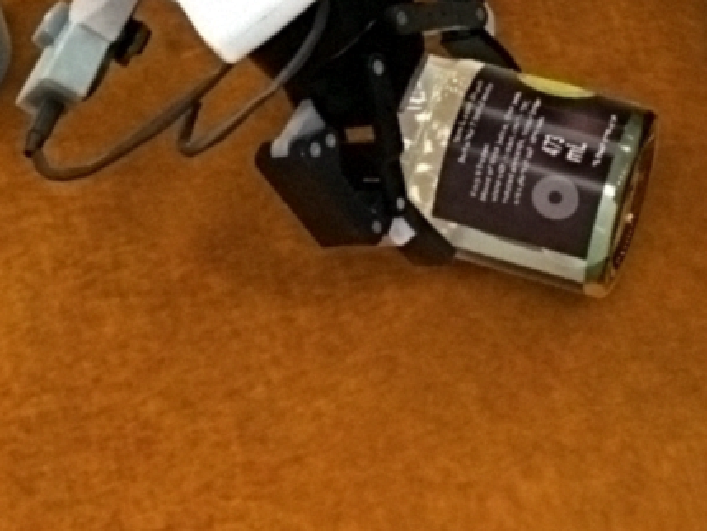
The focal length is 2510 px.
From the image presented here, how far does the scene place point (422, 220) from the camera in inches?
41.33

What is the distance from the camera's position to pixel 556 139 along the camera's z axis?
1043 millimetres

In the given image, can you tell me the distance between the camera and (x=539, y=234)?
104.6 centimetres

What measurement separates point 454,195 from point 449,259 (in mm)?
29

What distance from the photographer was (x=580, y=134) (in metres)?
1.043

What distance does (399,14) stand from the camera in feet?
3.389

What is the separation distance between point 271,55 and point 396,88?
2.63 inches

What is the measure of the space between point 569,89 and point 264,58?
14.2 centimetres

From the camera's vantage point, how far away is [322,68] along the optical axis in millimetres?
1009

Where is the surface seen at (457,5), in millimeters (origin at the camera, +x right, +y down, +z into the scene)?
(44, -110, 1068)

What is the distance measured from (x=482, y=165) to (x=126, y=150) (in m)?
0.167

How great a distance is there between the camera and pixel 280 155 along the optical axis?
39.44 inches

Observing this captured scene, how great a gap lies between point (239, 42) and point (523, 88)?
7.12 inches

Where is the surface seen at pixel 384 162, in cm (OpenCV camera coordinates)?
(1.3, -4.2, 102.9)

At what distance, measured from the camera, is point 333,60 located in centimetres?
101.2

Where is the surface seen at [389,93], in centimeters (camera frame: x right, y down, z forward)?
(1.5, -7.0, 102.8)

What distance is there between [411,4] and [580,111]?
0.275 feet

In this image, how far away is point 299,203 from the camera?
101.8cm
